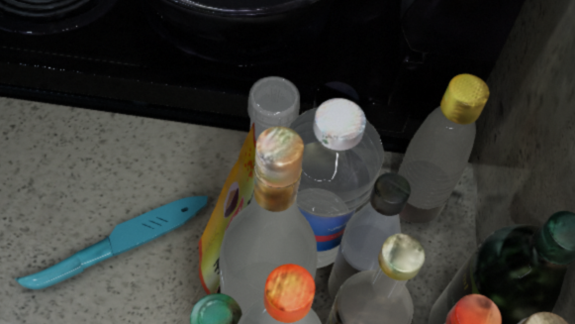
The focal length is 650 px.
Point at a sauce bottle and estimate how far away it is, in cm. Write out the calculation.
Position in the image: (427, 165)
Edge pixels: (413, 134), (468, 161)
Size in the image = √((468 − 413)² + (161 − 134)²) = 61 px
Physical size ≈ 5.7 cm
Distance from the camera = focal length × physical size / size in the image = 650 × 5.7 / 61 = 60.7 cm
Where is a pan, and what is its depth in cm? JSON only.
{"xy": [276, 30], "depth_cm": 70.1}
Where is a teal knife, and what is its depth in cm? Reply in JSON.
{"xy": [86, 256], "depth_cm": 64.2}
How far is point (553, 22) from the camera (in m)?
0.560
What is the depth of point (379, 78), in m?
0.709
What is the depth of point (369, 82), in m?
0.708
